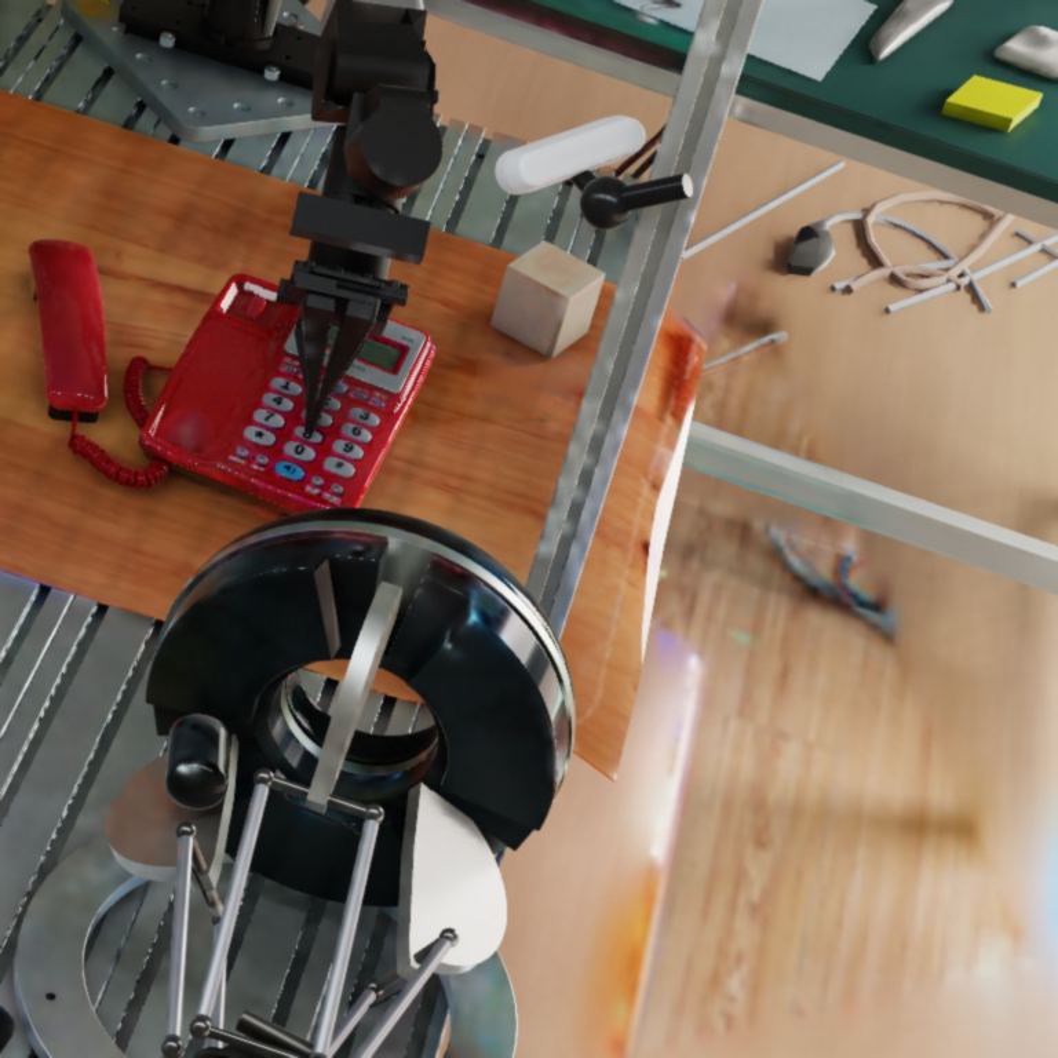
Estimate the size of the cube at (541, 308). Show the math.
Actual size ~ 8.1 cm
Edges: (523, 343), (570, 254)
Size in the image = sqrt((570 - 523)**2 + (343 - 254)**2) = 101 px
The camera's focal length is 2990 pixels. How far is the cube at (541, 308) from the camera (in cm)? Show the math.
Distance from the camera = focal length * actual size / size in the image = 2990 * 8.1 / 101 = 239.8 cm
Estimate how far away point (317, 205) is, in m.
1.992
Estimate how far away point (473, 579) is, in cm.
167.4
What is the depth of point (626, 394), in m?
1.744
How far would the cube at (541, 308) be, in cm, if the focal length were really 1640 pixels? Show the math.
Distance from the camera = focal length * actual size / size in the image = 1640 * 8.1 / 101 = 131.5 cm
